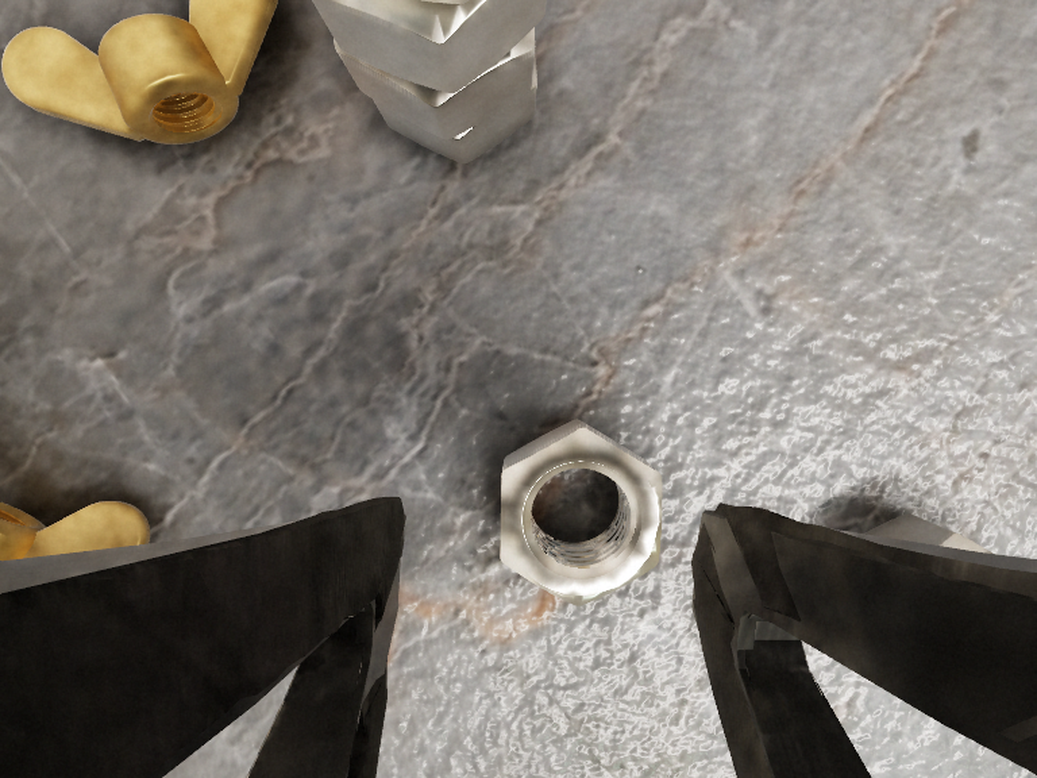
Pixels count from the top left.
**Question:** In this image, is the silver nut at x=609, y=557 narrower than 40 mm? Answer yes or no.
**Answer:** yes

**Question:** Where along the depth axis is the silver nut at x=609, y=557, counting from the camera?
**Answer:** roughly 85 mm

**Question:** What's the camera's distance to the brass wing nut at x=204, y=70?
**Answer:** roughly 79 mm

